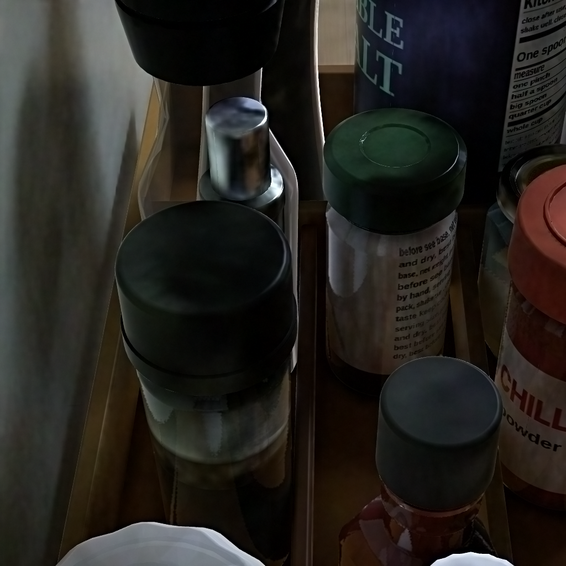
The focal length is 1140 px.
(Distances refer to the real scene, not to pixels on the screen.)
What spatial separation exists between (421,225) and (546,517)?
112mm

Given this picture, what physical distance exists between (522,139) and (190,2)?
166 mm

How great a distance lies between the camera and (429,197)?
35.9cm

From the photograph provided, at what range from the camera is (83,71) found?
41.0 cm

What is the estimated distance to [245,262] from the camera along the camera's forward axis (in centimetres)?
29.2

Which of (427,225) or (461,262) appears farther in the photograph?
(461,262)

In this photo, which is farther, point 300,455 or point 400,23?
point 400,23

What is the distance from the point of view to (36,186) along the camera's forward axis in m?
0.342

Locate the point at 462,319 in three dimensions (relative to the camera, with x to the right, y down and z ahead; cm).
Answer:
(6.7, 1.4, 42.3)

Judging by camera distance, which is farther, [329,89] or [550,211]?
[329,89]

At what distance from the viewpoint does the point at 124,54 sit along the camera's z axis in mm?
497

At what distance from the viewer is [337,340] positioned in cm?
41.8

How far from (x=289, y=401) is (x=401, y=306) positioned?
0.078 meters

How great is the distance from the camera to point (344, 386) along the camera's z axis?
434mm

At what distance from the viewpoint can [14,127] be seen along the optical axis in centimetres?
31.6

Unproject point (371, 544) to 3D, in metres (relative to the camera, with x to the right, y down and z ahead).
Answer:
(0.021, 0.062, 0.271)

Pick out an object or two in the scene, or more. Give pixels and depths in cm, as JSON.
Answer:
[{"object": "herb jar", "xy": [383, 218], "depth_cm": 36.3}]

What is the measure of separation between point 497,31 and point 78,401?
0.194m
